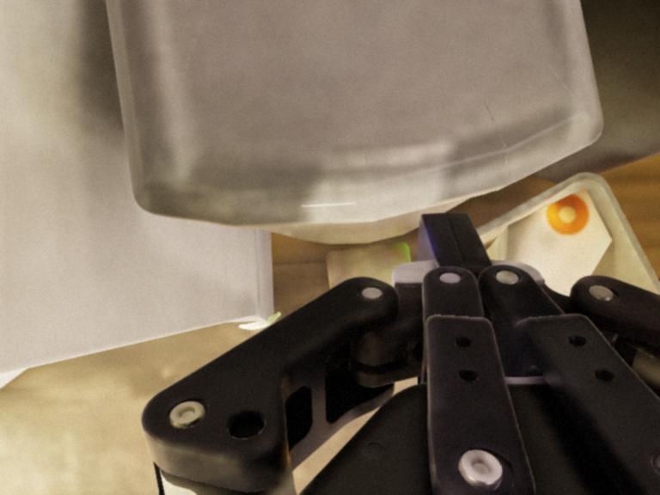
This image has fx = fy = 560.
Is the point at 3,76 at less than 0.1 m from the camera? (yes/no) -> No
Find the depth of the point at 479,162. -> 0.258 m
The point at 594,472 and the point at 40,204: which is further from the camera? -> The point at 40,204
Which is closest to the camera between the point at 446,66 and the point at 452,423? -> The point at 452,423
Straight-line distance, the point at 446,66 to the point at 452,423? -> 0.212 m
What's the camera's distance to the point at 143,175? -> 0.267 m
In three-dimensional space, how far apart are the point at 479,162 and the point at 40,204? -> 0.210 m
